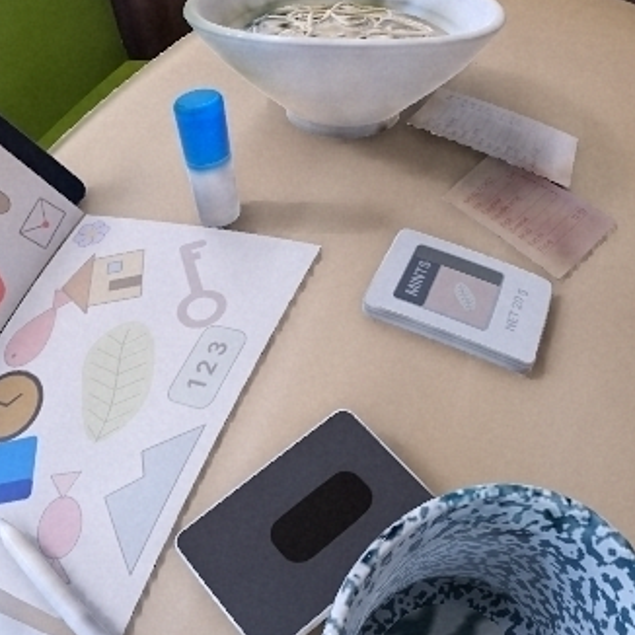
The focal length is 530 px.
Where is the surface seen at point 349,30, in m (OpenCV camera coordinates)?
(0.021, -0.211, 0.352)

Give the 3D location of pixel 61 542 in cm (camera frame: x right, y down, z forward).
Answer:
(-11.1, 9.0, 19.4)

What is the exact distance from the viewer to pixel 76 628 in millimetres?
162

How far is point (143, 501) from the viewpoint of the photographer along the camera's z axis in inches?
8.08

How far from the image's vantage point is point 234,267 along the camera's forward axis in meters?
0.286

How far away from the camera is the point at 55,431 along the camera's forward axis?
0.746 ft

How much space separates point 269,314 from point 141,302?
7.0 cm

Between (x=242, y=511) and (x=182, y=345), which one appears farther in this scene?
(x=182, y=345)

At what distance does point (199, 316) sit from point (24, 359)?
98 mm

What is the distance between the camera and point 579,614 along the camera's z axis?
0.129 m

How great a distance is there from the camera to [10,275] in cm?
28.3

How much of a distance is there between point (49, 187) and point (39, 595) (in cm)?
24.8

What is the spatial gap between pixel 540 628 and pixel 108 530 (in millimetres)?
177

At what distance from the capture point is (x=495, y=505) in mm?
120

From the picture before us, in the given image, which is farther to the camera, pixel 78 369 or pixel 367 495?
pixel 78 369

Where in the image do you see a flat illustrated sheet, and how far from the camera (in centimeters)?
[41, 447], 22.2 centimeters

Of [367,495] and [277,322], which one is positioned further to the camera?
[277,322]

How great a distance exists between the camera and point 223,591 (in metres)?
0.168
